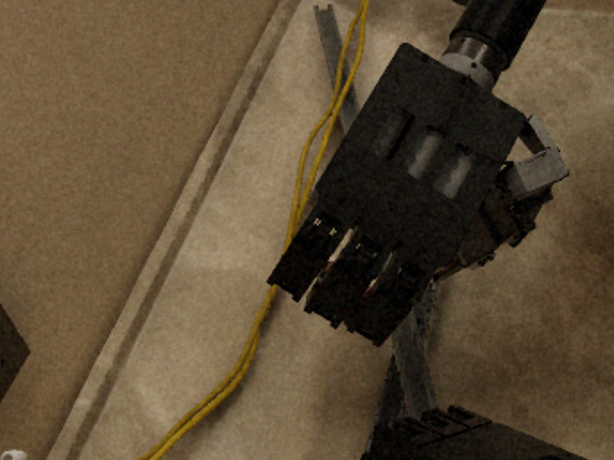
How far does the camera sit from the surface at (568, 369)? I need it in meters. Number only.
0.80
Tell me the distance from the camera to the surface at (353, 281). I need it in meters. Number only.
0.64
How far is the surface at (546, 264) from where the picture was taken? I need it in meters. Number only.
0.88
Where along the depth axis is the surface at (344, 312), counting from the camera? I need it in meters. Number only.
0.66
